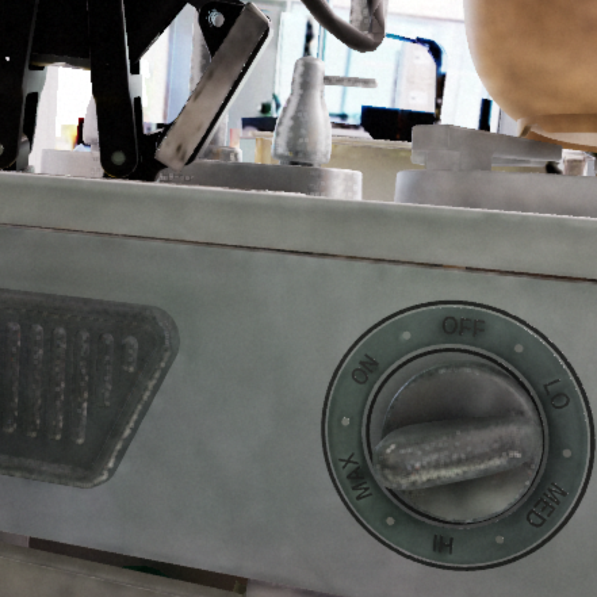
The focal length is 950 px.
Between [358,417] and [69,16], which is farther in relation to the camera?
[69,16]

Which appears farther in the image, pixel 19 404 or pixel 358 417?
pixel 19 404

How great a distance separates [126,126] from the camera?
316mm

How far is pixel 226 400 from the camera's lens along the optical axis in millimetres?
220

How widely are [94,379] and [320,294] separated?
5.9 cm

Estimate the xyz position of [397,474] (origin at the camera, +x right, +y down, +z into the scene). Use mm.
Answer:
(19, 34, 185)

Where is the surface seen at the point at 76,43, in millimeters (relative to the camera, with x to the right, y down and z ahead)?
(-72, -82, 312)

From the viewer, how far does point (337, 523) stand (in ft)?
0.703

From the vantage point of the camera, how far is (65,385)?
230mm

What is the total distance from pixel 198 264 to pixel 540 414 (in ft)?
0.274

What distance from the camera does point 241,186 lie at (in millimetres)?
427

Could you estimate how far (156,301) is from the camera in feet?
0.735

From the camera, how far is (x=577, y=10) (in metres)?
0.244

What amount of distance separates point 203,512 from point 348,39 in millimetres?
129

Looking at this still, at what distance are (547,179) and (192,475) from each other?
118 mm

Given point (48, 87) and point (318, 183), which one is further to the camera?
point (48, 87)

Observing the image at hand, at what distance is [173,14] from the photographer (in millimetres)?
316
